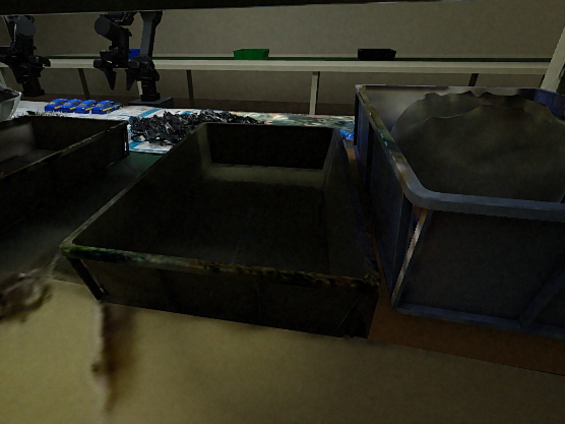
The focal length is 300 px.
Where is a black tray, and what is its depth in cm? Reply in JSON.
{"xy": [228, 196], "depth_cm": 53.4}
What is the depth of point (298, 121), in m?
0.948
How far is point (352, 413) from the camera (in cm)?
23.2
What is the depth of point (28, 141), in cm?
74.7
